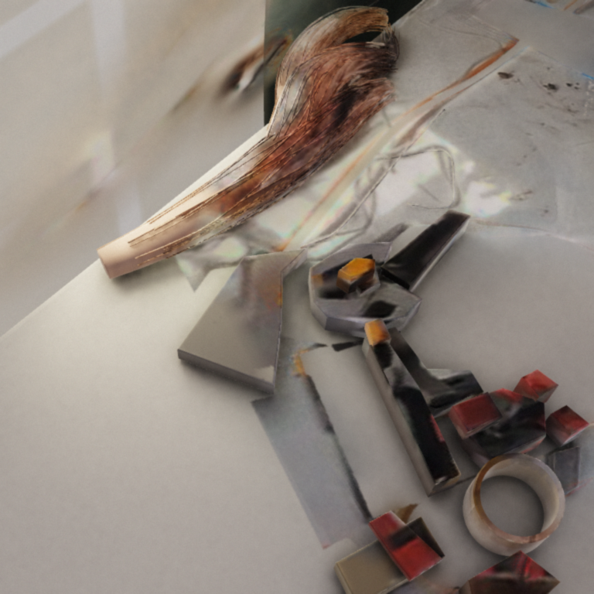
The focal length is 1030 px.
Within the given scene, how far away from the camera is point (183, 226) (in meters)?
0.909

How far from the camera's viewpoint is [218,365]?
2.848ft

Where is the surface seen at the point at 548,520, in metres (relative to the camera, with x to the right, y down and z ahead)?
(0.201, 0.178, 0.823)

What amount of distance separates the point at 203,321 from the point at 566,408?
311mm

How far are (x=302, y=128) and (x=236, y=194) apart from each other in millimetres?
92

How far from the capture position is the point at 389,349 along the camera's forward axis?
0.860 meters

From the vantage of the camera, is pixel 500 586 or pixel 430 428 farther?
pixel 430 428

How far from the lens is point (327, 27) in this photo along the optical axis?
102.1 cm

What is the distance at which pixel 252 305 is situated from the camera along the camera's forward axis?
0.893m

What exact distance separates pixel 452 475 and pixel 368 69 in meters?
0.415

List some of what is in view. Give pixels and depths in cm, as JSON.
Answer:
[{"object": "grey angular block", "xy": [254, 298], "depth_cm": 89.6}, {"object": "black red hardware", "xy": [500, 409], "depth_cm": 84.7}, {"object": "small red block", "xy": [406, 542], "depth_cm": 79.3}, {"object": "grey metallic hardware", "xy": [336, 297], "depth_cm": 89.1}]

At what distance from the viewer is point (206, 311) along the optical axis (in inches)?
34.97

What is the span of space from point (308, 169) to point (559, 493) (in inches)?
14.34

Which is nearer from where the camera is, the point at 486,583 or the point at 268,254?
the point at 486,583

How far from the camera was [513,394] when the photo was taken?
33.63 inches

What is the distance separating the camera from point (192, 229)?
2.991 ft

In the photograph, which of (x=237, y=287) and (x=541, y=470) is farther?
(x=237, y=287)

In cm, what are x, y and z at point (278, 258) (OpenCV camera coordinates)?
(-1.7, -3.4, 91.5)
